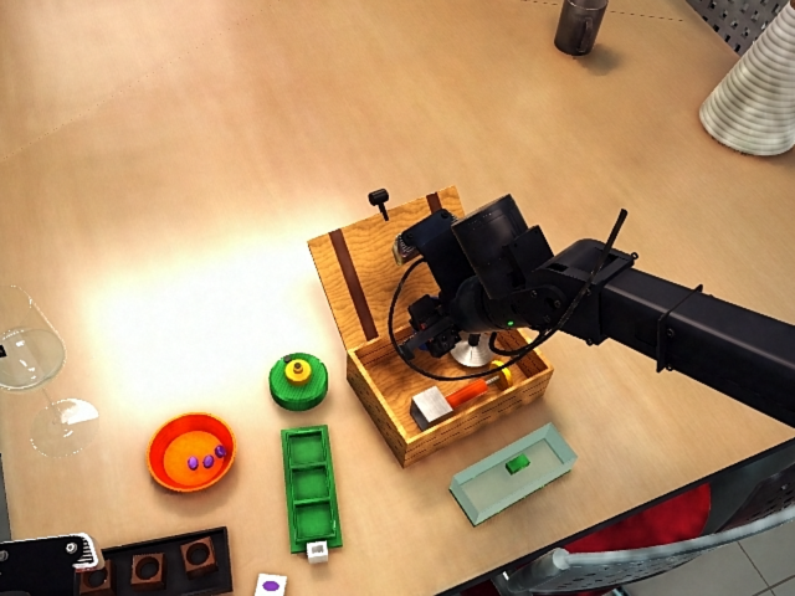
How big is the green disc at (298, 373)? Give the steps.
Real span ≈ 7.2 cm
Opposite edges: (298, 352), (298, 410)
Span in the image = 410 − 352 = 58 px
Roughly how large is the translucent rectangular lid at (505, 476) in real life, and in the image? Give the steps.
Real span ≈ 14.1 cm
Opposite edges: (458, 504), (566, 441)
Span in the image = √((566 − 458)² + (504 − 441)²) = 125 px
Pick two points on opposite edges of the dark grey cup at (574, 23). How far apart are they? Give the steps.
Real span ≈ 7.2 cm
Opposite edges: (559, 20), (598, 30)
Span in the image = √((598 − 559)² + (30 − 20)²) = 40 px
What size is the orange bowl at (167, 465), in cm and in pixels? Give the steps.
Real span ≈ 9.4 cm
Opposite edges: (160, 483), (222, 420)
Span in the image = √((222 − 160)² + (483 − 420)²) = 88 px
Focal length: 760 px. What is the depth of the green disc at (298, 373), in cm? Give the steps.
Depth = focal length × real span ÷ span in the image = 760 × 7.2 ÷ 58 = 94.3 cm
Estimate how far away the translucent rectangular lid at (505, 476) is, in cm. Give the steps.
Depth = focal length × real span ÷ span in the image = 760 × 14.1 ÷ 125 = 85.7 cm
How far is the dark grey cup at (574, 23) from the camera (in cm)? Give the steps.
Depth = focal length × real span ÷ span in the image = 760 × 7.2 ÷ 40 = 136.8 cm
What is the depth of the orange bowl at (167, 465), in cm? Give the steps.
Depth = focal length × real span ÷ span in the image = 760 × 9.4 ÷ 88 = 81.2 cm
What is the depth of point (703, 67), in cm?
139.3
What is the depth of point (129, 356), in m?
0.928
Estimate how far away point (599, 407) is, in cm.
92.9
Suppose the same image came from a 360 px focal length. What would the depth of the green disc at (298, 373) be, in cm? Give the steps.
Depth = focal length × real span ÷ span in the image = 360 × 7.2 ÷ 58 = 44.7 cm
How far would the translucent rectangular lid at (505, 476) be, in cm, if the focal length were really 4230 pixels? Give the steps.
Depth = focal length × real span ÷ span in the image = 4230 × 14.1 ÷ 125 = 477.1 cm
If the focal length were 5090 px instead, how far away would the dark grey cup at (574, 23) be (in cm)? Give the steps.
Depth = focal length × real span ÷ span in the image = 5090 × 7.2 ÷ 40 = 916.2 cm
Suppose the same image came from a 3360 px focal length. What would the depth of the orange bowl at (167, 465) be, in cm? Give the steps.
Depth = focal length × real span ÷ span in the image = 3360 × 9.4 ÷ 88 = 358.9 cm
